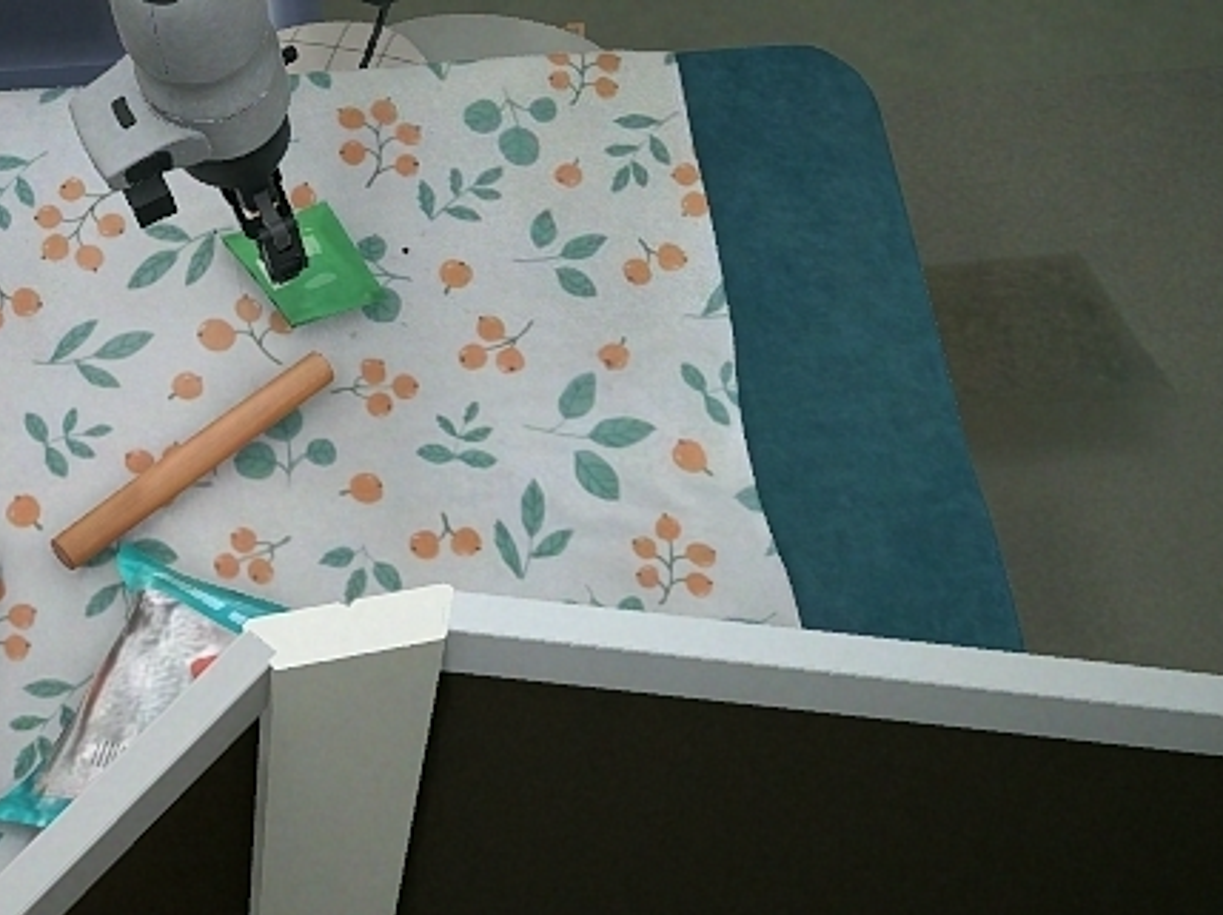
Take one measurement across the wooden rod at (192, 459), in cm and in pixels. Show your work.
Actual span ≈ 24.5 cm
Edge pixels: (57, 558), (327, 362)
Span in the image = sqrt((327 - 57)^2 + (558 - 362)^2) = 334 px
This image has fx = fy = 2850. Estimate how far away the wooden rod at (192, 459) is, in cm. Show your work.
Distance = focal length * actual span / span in the image = 2850 * 24.5 / 334 = 209.1 cm
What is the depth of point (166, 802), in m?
0.84
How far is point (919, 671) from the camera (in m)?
0.86
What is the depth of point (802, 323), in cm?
214.1
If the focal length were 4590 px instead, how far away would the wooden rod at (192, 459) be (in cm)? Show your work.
Distance = focal length * actual span / span in the image = 4590 * 24.5 / 334 = 336.7 cm
